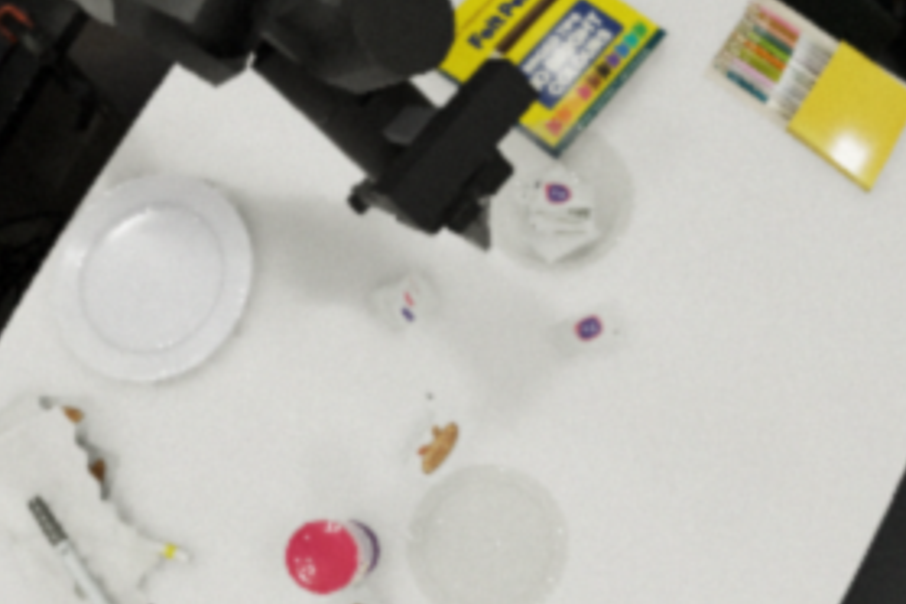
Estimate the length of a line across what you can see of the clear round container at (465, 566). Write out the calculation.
Real size ≈ 12.5 cm
Edges: (406, 545), (568, 545)
Size in the image = 568 - 406 = 162 px
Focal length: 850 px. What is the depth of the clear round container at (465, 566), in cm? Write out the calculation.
Depth = focal length * real size / size in the image = 850 * 12.5 / 162 = 65.6 cm
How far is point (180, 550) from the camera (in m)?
0.671
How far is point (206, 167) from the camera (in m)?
0.739
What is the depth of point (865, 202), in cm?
65.6
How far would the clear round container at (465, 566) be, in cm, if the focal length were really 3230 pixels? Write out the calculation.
Depth = focal length * real size / size in the image = 3230 * 12.5 / 162 = 249.2 cm
